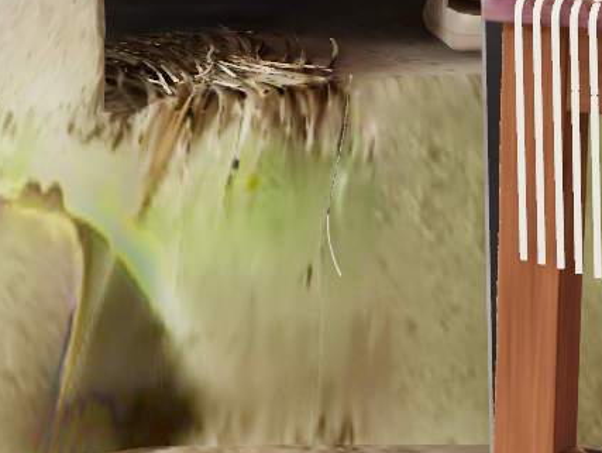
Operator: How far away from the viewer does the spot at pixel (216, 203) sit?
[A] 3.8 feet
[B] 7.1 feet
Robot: B
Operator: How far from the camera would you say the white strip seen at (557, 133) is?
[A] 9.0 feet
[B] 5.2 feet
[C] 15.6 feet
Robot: B
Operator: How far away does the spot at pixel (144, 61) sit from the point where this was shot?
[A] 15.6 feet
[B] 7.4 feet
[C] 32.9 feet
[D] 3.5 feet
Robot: B
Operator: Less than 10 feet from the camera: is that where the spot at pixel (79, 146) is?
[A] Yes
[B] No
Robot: A
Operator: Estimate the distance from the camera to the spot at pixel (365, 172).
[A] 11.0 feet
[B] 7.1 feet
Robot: B
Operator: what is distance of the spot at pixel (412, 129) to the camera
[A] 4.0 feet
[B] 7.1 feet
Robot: B
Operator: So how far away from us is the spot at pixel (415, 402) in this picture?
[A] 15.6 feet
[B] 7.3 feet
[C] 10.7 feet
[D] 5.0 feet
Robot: B
